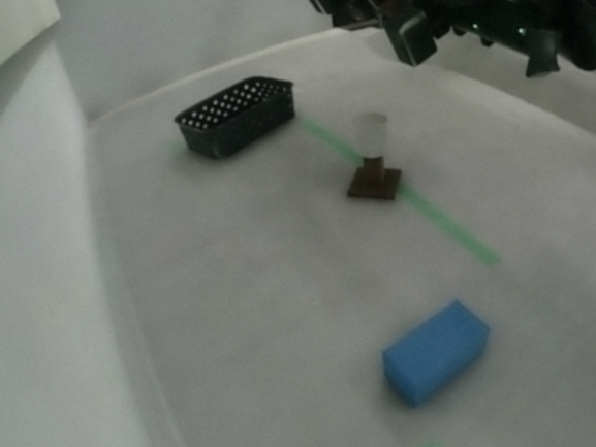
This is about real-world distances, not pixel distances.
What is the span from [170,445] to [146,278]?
22.6 cm

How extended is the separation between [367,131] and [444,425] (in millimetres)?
318

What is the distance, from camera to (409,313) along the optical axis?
0.364m

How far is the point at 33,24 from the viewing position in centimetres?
40.3

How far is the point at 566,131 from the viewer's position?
0.562 meters

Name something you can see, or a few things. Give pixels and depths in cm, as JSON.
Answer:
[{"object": "black basket", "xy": [223, 139], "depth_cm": 63.4}, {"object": "blue block", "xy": [458, 347], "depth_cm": 28.3}, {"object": "post", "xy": [365, 186], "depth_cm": 51.2}]

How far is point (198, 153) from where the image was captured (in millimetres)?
690

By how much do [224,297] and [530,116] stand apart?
1.884 feet

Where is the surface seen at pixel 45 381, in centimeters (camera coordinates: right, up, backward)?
(-14.6, -8.2, -19.1)

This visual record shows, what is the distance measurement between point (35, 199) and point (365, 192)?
37.0 cm

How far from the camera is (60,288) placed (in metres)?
0.297

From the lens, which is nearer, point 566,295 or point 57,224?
point 566,295

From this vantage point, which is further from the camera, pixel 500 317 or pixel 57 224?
pixel 57 224

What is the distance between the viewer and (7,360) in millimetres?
163

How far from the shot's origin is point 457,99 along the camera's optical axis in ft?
2.257

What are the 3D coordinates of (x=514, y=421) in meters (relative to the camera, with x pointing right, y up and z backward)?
(0.167, -0.153, -0.260)

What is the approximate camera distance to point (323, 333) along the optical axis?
1.203 ft
